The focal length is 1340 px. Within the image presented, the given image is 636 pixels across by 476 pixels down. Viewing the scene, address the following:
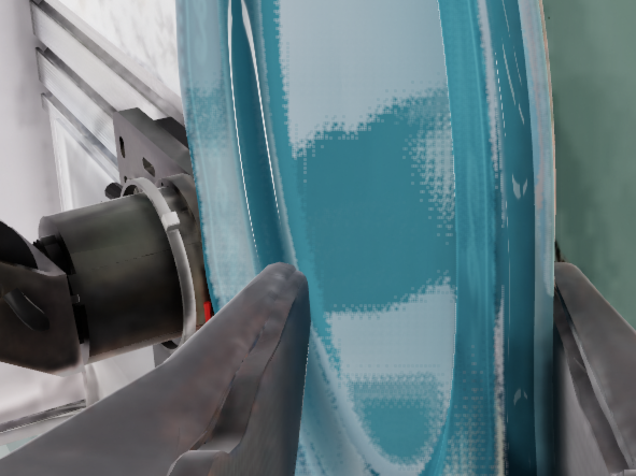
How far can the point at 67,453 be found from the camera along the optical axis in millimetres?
91

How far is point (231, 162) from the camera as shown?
287 millimetres

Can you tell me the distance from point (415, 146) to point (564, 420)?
0.07 meters

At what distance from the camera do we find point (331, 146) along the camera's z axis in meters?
0.23

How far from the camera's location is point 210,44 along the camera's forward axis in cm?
28.9

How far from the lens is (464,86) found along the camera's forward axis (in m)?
0.13

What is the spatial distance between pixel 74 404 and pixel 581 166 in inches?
31.48

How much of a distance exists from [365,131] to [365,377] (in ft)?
0.14

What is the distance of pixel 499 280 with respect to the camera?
11.9 centimetres

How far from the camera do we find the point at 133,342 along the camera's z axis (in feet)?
1.77

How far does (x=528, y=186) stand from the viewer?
11.2 cm

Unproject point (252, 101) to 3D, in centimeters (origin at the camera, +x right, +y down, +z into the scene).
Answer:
(-1.3, -2.8, 27.8)

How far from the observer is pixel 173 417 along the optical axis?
0.10 meters

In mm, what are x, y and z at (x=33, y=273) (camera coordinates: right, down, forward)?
(-102, 13, 499)

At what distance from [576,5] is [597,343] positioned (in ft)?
0.35

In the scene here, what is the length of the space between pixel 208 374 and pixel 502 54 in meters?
0.04

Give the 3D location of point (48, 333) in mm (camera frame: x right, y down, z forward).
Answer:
(-98, 35, 507)
